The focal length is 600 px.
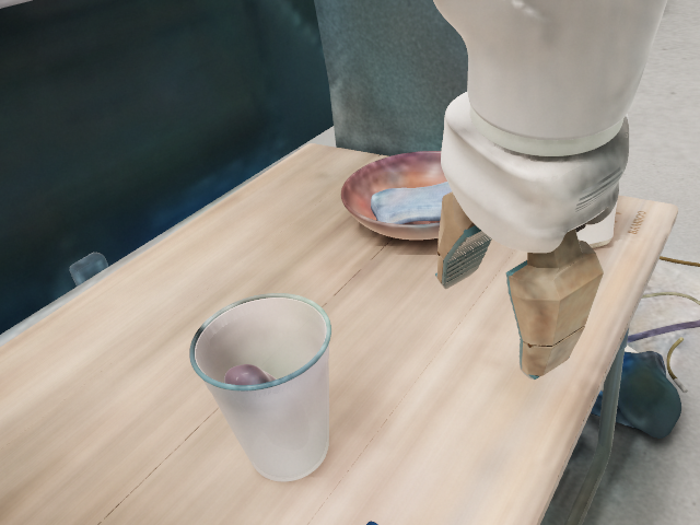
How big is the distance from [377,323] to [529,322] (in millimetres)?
302

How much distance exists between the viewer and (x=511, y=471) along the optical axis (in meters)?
0.47

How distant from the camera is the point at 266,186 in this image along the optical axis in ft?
3.08

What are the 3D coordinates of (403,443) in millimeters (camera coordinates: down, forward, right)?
(151, 503, 44)

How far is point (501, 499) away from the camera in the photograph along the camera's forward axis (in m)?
0.45

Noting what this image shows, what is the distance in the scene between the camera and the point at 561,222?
0.30 meters

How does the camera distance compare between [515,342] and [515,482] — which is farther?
[515,342]

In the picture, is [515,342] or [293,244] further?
[293,244]

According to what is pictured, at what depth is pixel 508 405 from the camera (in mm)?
523

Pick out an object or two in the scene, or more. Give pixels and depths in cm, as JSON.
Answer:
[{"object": "white cup", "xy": [280, 348], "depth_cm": 50.4}]

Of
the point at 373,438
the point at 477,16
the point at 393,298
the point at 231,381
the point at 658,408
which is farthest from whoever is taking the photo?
the point at 658,408

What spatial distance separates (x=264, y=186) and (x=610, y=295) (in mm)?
535

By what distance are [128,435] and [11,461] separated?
10.4cm

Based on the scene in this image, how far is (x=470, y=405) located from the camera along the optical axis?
20.79 inches

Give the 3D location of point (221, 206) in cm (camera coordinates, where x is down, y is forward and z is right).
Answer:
(-8.4, 90.2, -19.2)

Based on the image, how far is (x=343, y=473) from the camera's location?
1.593 feet

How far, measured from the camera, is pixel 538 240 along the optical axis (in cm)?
30.5

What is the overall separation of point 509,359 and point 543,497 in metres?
0.15
